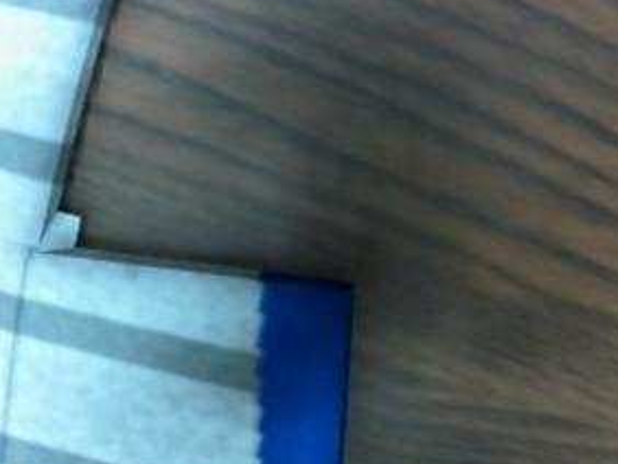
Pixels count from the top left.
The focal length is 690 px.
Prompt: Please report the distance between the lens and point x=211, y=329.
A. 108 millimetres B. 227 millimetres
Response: A

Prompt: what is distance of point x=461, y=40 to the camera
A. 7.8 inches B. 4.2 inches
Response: B

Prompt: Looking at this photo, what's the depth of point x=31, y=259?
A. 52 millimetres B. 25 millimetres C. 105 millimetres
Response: C

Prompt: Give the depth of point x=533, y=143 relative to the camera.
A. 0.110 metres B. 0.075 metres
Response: A

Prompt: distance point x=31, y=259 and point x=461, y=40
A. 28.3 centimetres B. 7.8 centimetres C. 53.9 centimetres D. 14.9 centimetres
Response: B

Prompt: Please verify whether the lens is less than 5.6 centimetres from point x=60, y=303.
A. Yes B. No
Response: B

